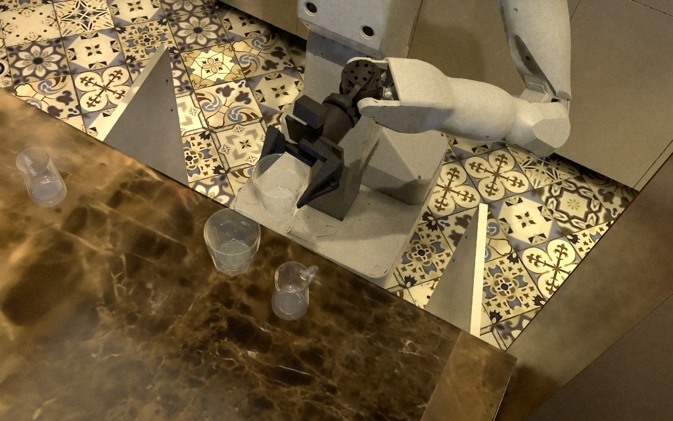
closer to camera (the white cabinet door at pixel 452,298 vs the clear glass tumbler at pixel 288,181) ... the clear glass tumbler
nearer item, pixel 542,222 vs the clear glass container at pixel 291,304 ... the clear glass container at pixel 291,304
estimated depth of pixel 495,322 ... 2.08 m
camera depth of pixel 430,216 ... 2.27 m
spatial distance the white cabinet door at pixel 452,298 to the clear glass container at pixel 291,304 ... 0.64 m
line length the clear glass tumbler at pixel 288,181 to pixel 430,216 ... 1.33 m
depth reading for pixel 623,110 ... 2.09 m
